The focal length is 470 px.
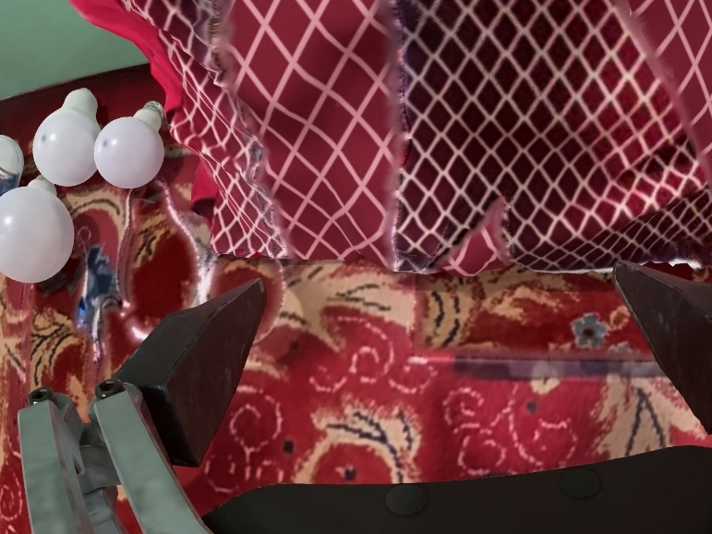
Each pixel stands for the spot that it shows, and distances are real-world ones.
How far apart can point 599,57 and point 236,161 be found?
0.202 m

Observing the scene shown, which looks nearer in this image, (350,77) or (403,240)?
(350,77)

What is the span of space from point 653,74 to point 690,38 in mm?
28

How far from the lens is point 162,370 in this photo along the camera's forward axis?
0.260ft

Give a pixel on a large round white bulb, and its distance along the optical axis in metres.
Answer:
(40, 237), 0.307 metres

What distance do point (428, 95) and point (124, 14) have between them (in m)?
0.161

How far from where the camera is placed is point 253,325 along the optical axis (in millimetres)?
121

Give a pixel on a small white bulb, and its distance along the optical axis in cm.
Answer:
(120, 158), 33.4 cm

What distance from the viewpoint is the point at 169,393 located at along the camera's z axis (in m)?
0.076

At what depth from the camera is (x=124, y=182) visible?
1.150ft

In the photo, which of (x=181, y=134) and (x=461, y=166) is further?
(x=181, y=134)

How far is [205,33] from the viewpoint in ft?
0.615

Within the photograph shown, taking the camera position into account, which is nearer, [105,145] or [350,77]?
[350,77]

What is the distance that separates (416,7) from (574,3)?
2.87 inches

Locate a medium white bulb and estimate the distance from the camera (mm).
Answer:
(68, 153), 349 mm

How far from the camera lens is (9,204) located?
0.296m

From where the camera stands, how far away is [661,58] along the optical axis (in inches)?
6.76

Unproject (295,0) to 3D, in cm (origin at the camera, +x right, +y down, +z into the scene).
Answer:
(-2.8, -11.5, 18.2)

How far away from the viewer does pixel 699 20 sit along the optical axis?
15.9 cm

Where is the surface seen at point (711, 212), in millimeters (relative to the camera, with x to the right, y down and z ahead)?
(217, -30, 230)
